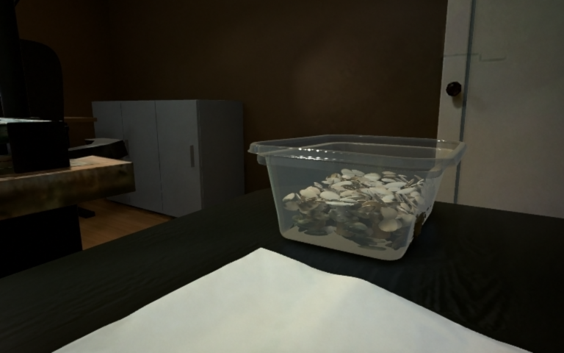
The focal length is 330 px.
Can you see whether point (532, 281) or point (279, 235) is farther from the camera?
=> point (279, 235)
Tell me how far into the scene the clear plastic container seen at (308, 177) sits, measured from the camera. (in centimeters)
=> 22.9 cm
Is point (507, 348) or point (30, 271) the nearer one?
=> point (507, 348)
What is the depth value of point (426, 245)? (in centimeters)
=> 25.3 cm
